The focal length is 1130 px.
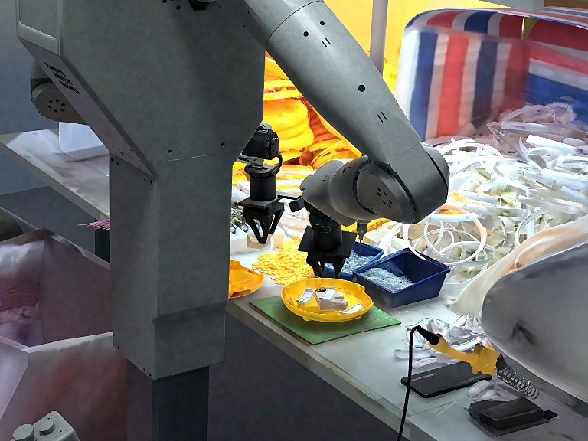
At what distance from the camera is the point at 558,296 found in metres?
1.911

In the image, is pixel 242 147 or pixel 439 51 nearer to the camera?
pixel 242 147

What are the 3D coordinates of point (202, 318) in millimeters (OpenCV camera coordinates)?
(-167, 179, 2077)

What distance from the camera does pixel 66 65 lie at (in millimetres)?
1769

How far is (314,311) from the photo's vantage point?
231.5 cm

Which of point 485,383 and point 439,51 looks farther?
point 439,51

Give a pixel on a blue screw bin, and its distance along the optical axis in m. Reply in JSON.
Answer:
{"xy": [427, 272], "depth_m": 2.480}

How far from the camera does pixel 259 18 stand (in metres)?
1.675

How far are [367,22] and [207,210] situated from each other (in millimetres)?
1743

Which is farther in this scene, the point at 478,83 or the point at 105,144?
the point at 478,83

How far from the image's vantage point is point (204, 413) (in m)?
2.175

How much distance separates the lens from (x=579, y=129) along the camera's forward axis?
108.28 inches

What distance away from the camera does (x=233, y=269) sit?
254.1 cm

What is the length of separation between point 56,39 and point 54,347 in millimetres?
893

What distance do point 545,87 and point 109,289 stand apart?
50.55 inches

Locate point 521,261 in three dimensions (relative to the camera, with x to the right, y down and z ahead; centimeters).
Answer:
(43.7, 7.9, 218.5)

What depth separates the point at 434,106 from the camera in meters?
2.969

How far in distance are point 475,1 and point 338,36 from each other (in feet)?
5.513
